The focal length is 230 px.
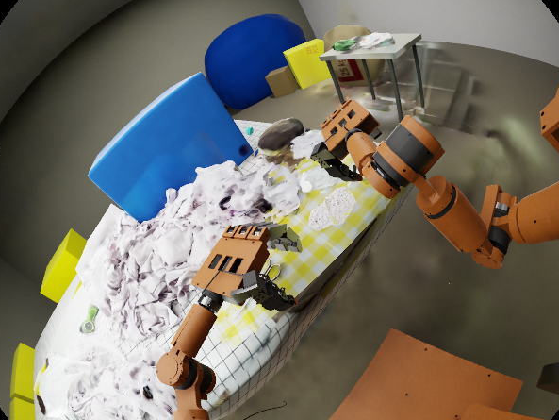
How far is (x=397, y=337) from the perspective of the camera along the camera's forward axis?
690mm

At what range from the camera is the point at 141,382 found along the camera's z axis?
0.45 meters

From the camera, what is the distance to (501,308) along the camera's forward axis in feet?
2.35

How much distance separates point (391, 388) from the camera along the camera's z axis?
0.58 m

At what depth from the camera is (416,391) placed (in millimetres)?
529

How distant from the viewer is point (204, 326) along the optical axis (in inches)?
13.63

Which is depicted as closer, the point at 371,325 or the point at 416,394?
the point at 416,394

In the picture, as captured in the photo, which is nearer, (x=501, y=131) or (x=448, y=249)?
(x=448, y=249)

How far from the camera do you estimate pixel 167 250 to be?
0.68 meters

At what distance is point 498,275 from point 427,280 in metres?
0.43

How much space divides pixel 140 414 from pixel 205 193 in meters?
0.75

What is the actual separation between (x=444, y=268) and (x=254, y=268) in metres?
1.13

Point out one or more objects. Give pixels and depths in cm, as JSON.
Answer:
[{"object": "white crumpled fabric", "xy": [83, 393], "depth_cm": 50.0}, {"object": "blue panel", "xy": [167, 143], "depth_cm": 79.7}]

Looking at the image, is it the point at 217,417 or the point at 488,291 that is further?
the point at 488,291

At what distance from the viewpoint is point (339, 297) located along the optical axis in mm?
1204

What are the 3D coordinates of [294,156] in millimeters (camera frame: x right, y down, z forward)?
(58, -208, 889)

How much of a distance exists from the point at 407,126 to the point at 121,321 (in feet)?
3.31

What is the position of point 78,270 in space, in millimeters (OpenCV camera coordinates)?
(-755, 220, 628)
